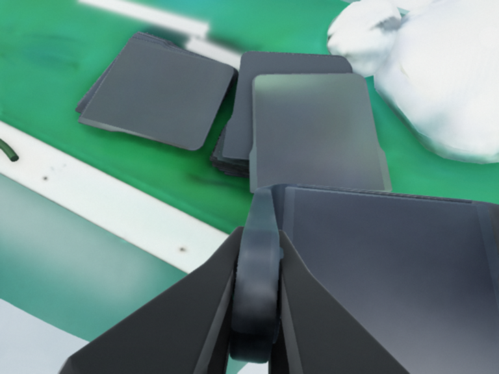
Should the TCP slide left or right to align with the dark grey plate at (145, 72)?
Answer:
left
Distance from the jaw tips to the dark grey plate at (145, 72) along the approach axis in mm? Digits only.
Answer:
307
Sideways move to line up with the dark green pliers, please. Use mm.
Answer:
left 291
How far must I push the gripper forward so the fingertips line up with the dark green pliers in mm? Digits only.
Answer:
218
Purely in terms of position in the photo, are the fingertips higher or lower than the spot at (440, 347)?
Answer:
higher
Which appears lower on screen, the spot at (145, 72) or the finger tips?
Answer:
the finger tips
